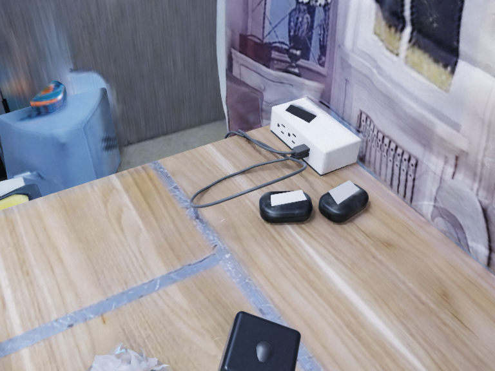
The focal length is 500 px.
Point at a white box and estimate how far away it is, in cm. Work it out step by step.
Location: (297, 122)
Edge pixels: (281, 104), (348, 165)
Span in the image = √((348 − 281)² + (165 − 104)²) = 91 px
Real span ≈ 14.9 cm
Depth = focal length × real span / span in the image = 500 × 14.9 / 91 = 81.9 cm
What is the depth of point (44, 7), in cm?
170.0
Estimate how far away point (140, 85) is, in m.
2.058
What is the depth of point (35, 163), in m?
1.744
